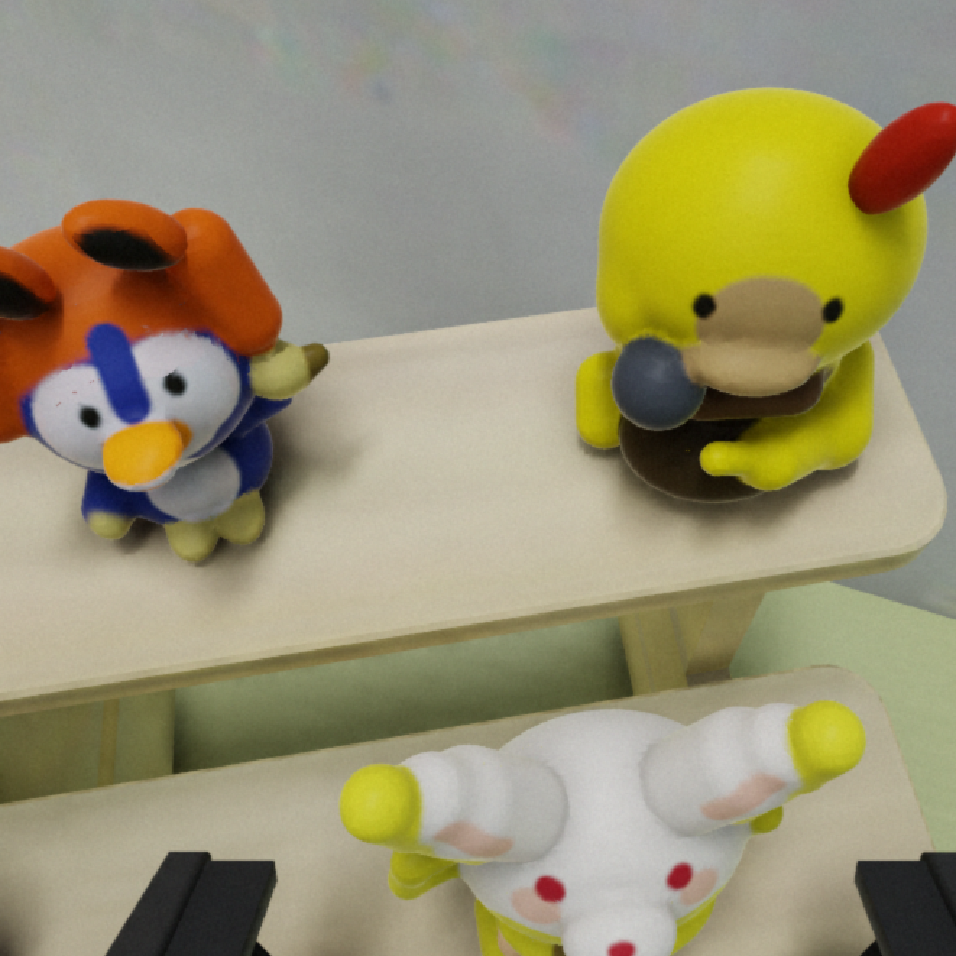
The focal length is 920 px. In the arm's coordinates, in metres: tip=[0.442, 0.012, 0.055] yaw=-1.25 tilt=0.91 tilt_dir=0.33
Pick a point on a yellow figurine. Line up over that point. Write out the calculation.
Yellow figurine: at (754, 201)
Where the gripper would land: (564, 891)
Offset right in the picture: about 0.020 m
Offset up in the picture: about 0.059 m
Picture right, in the arm's axes = (cos(yaw), sin(yaw)) = (cos(-1.25), sin(-1.25)) = (0.315, -0.949)
Picture up, in the arm's axes = (-sin(yaw), cos(yaw)) = (0.949, 0.315)
Move = offset right * picture right + offset up * picture up = 0.020 * (0.315, -0.949) + 0.059 * (0.949, 0.315) = (0.062, 0.000) m
Goal = tip + move = (0.442, 0.012) + (0.062, 0.000) = (0.504, 0.012) m
Length of the move = sqrt(0.062^2 + 0.000^2) = 0.062 m
Already lined up (within 0.02 m)? 0.062 >= 0.02, so no
